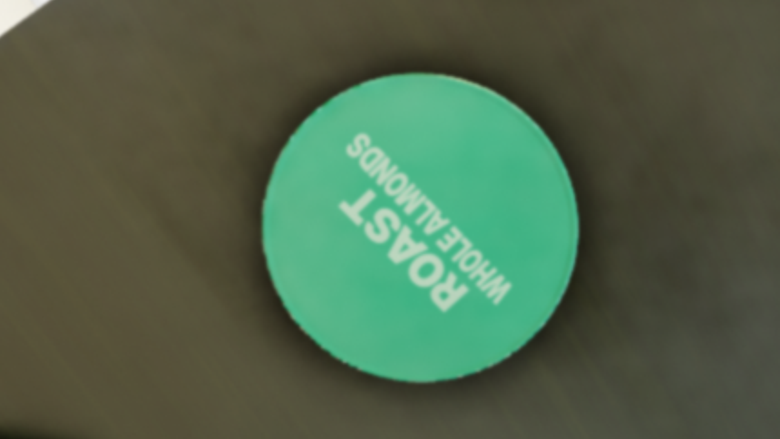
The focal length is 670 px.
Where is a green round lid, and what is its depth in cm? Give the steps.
Location: (390, 245)
Edges: (261, 227), (578, 227)
Size in pixels = 578 - 261 = 317 px
True size ≈ 8.9 cm
Distance = focal length × true size / size in pixels = 670 × 8.9 / 317 = 18.8 cm
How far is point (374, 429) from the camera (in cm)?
20.7
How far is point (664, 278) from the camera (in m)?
0.195
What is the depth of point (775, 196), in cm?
18.9
